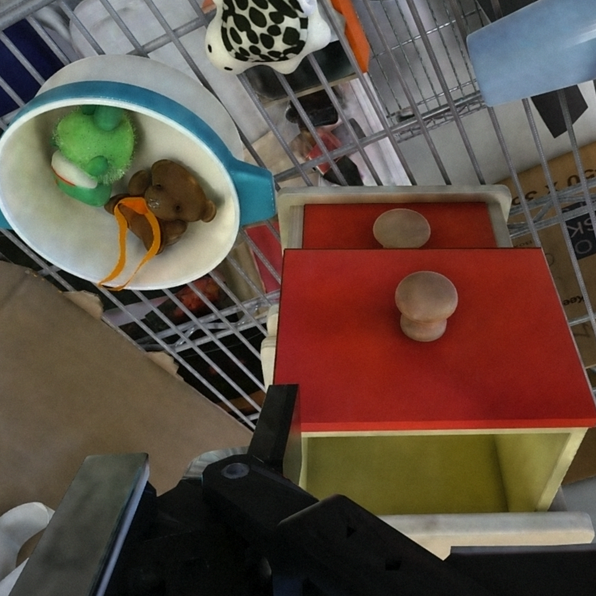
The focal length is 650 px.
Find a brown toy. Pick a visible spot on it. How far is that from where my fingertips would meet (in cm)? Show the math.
Where the fingertips would meet: at (465, 396), depth ≈ 17.1 cm
Brown toy: at (170, 205), depth ≈ 37.8 cm
Forward = object depth - fingertip depth = 37.8 - 17.1 = 20.7 cm
Right of the fingertips ≈ -14.1 cm
Down from the fingertips ≈ -7.6 cm
Straight-line distance = √(forward² + right² + down²) = √(20.7² + (-14.1)² + (-7.6)²) = 26.2 cm
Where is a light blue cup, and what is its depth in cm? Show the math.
Position in the image: (525, 63)
Edges: (532, 3), (555, 89)
Size in pixels = √((555 - 532)² + (89 - 3)²) = 89 px
Real size ≈ 4.3 cm
Distance = focal length × real size / size in pixels = 650 × 4.3 / 89 = 31.4 cm
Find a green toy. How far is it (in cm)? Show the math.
Position in the image: (95, 136)
Edges: (52, 155), (134, 155)
Size in pixels = 134 - 52 = 82 px
Real size ≈ 4.7 cm
Distance = focal length × real size / size in pixels = 650 × 4.7 / 82 = 37.3 cm
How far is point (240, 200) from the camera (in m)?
0.345
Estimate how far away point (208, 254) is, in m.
0.383
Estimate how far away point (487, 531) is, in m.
0.270
